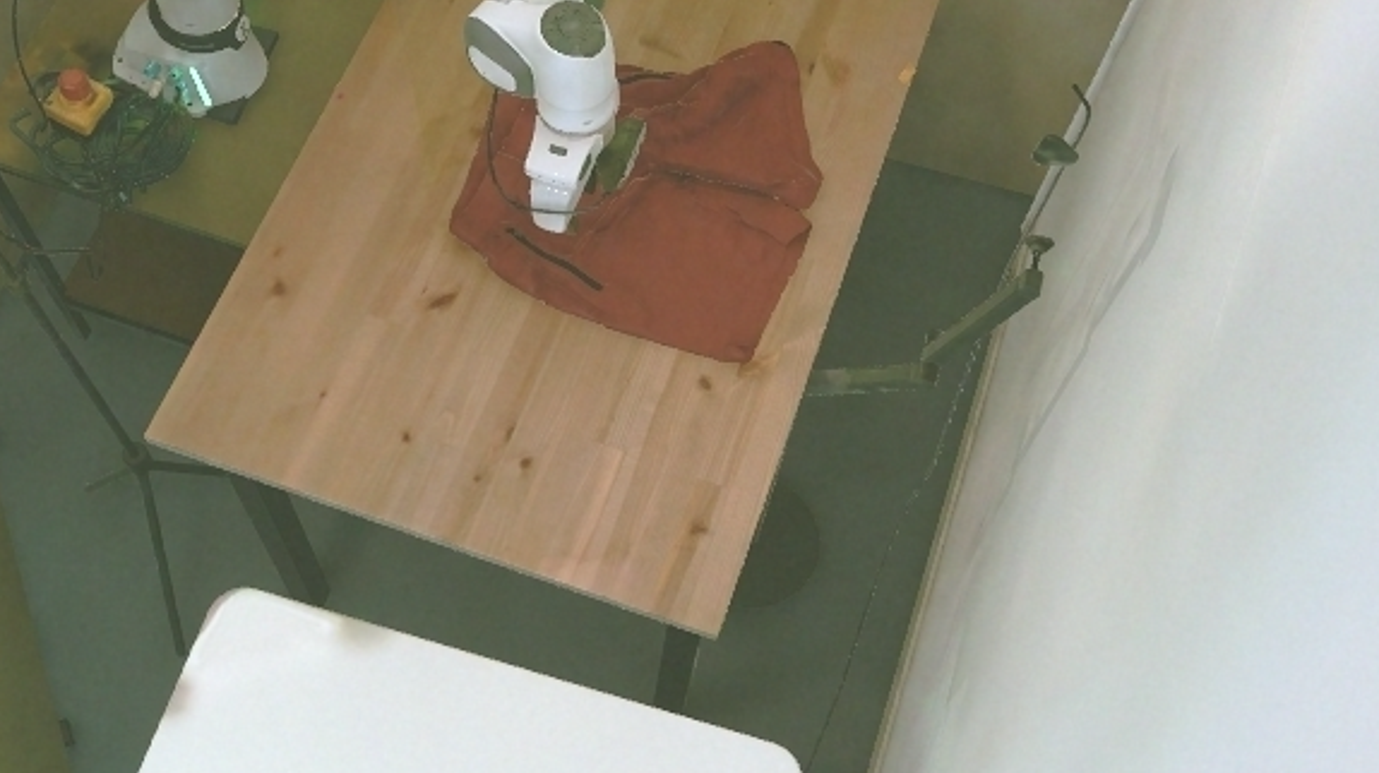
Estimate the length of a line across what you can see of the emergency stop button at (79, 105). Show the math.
Actual size ≈ 8.4 cm
Edge pixels: (65, 131), (94, 81)
Apparent size = √((94 - 65)² + (131 - 81)²) = 58 px
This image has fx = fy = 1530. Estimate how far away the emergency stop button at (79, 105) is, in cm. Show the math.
Depth = focal length · actual size / apparent size = 1530 · 8.4 / 58 = 221.6 cm
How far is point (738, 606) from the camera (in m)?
2.558
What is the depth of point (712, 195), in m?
2.028
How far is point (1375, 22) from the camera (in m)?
1.016
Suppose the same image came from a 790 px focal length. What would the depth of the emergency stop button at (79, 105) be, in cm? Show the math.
Depth = focal length · actual size / apparent size = 790 · 8.4 / 58 = 114.4 cm
